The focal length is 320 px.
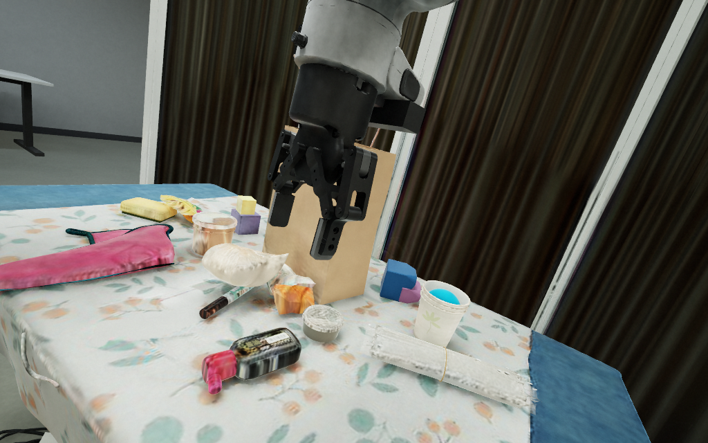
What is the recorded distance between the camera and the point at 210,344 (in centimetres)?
38.3

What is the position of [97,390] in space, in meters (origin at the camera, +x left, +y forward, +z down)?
(0.240, 0.295, 0.157)

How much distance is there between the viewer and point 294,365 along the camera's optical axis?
1.259 feet

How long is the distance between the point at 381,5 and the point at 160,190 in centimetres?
86.2

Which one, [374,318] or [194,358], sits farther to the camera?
[374,318]

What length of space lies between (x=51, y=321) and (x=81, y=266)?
96 millimetres

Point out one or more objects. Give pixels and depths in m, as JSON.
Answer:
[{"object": "dark bottle", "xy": [268, 344], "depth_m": 0.364}]

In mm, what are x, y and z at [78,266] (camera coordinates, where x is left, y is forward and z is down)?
(377, 432, 61)

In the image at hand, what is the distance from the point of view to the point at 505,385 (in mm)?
394

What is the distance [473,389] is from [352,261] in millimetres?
258

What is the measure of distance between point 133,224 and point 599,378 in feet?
2.939

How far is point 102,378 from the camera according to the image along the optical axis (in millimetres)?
307

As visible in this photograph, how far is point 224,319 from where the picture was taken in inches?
17.02

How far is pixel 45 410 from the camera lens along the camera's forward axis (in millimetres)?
362

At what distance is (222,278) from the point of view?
0.437m

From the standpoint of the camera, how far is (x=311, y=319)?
0.441 meters

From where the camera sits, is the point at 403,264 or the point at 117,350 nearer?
the point at 117,350
